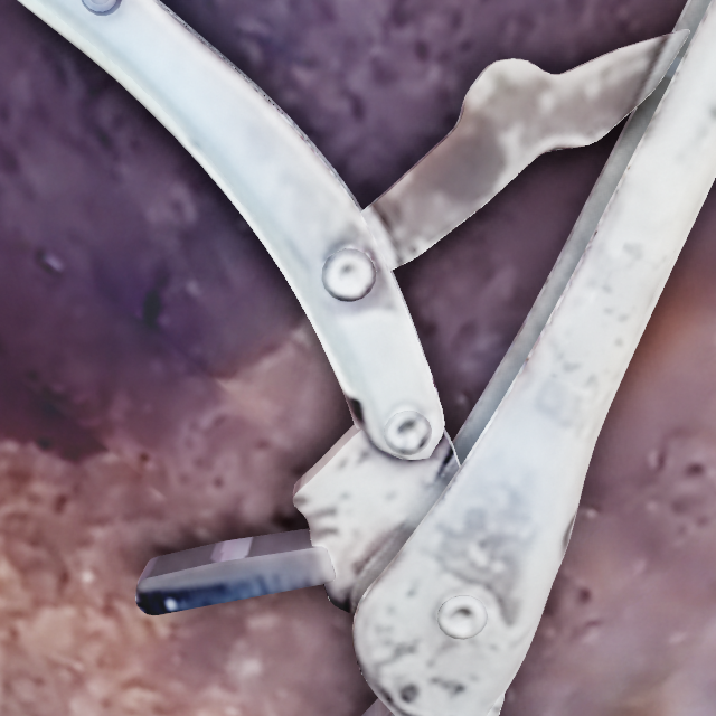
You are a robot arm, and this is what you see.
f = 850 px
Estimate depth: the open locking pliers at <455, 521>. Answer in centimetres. about 14.8 cm
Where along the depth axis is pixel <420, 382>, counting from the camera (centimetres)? about 14.4 cm
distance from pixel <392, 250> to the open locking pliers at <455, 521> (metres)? about 0.049 m
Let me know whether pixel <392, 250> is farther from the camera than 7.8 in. no
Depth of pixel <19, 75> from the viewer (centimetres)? about 14.3 cm
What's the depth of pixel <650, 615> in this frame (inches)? about 6.7 in
